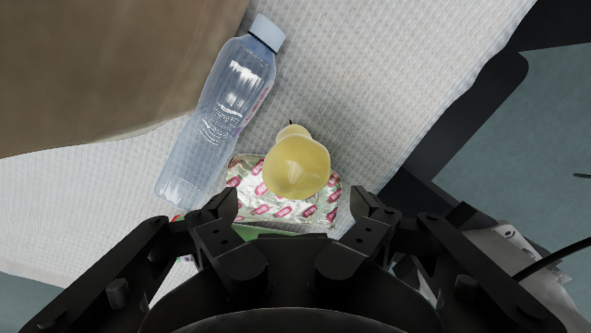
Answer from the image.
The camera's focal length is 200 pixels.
The yellow pear at pixel (x=300, y=158) lies roughly 4.2 cm from the fingertips.
The clear plastic bottle at pixel (x=218, y=132) lies roughly 11.4 cm from the fingertips.
Relative to the gripper's fingertips, the point at (x=189, y=58) is positioned 8.0 cm to the left, 10.2 cm up and 2.5 cm forward.
